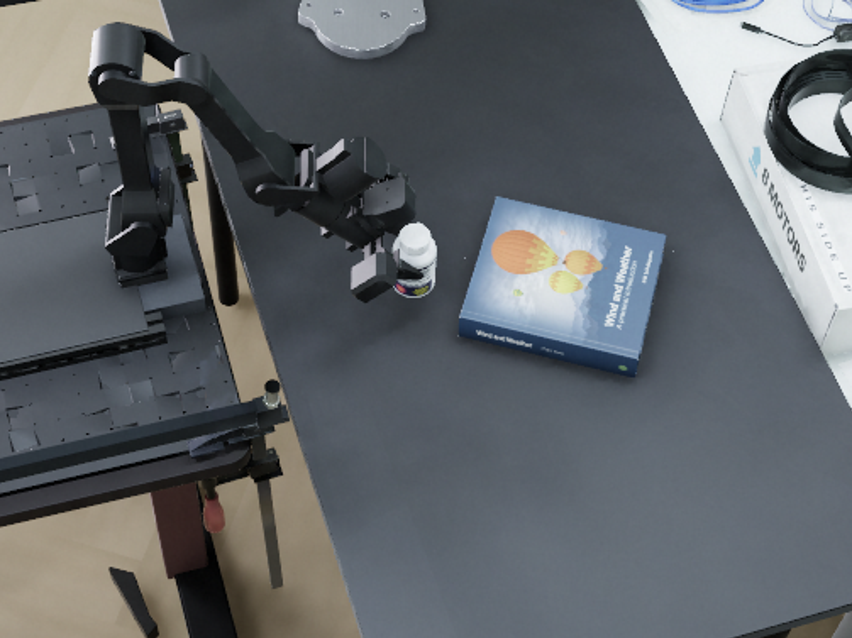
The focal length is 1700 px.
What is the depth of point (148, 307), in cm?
215.4
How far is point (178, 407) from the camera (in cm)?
210.9
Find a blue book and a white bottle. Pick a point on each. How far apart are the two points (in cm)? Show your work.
Blue book: at (556, 278), depth ≈ 223.5 cm
White bottle: at (424, 283), depth ≈ 218.2 cm
Difference across the image ≈ 17.4 cm
Depth difference = 223.5 - 218.2 = 5.3 cm
Distance = sqrt(difference across the image^2 + depth difference^2) = sqrt(17.4^2 + 5.3^2) = 18.2 cm
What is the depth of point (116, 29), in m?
1.85
